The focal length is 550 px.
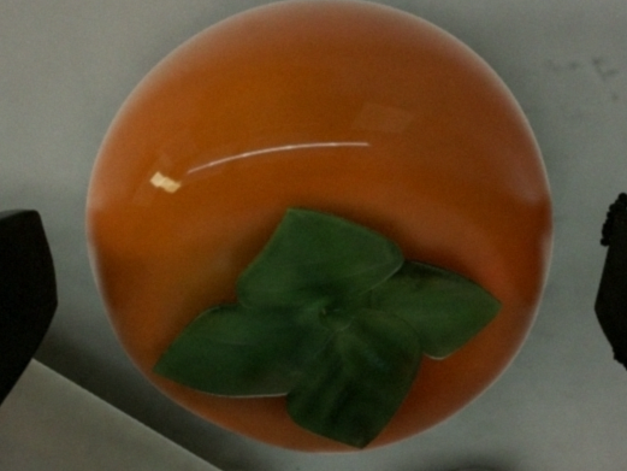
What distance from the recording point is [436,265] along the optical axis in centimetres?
8.2

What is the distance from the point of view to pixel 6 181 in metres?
0.140

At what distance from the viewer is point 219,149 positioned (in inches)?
2.61

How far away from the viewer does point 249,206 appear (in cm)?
6.8

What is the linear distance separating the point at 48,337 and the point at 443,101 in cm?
15.6

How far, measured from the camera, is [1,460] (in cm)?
13.1

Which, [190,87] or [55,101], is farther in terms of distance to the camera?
[55,101]

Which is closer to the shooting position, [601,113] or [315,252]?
[315,252]

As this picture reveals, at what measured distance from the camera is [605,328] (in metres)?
0.100

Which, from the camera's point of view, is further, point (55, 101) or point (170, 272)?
point (55, 101)

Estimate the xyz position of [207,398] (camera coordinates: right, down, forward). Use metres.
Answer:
(-0.018, 0.028, 0.097)

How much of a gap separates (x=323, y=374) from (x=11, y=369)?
5.1 centimetres

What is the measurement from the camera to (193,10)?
0.368 ft

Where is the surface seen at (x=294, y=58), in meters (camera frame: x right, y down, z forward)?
(-0.002, -0.022, 0.069)

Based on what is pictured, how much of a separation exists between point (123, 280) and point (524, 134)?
62 mm

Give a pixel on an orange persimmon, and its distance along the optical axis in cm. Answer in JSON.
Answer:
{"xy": [308, 212], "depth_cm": 6.8}

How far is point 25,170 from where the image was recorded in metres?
0.138
